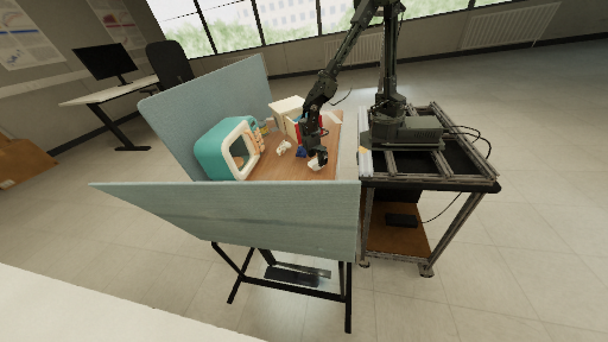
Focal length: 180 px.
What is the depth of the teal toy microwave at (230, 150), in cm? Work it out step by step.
Actual size ≈ 22.5 cm
Opposite edges: (205, 172), (258, 129)
Apparent size = √((258 - 205)² + (172 - 129)²) = 68 px
Depth = focal length · actual size / apparent size = 180 · 22.5 / 68 = 59.6 cm
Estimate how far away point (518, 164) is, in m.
1.285
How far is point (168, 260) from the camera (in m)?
1.135
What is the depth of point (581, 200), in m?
1.019
